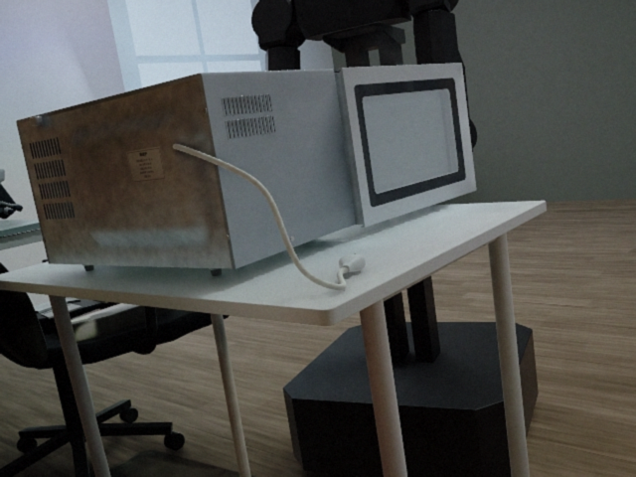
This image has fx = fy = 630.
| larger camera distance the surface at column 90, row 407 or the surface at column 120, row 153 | The surface at column 90, row 407 |
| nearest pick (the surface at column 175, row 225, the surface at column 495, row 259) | The surface at column 175, row 225 |
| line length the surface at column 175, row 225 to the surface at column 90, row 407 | 24.5 inches |
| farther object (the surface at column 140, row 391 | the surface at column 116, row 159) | The surface at column 140, row 391 |
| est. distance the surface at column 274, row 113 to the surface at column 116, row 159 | 8.7 inches |
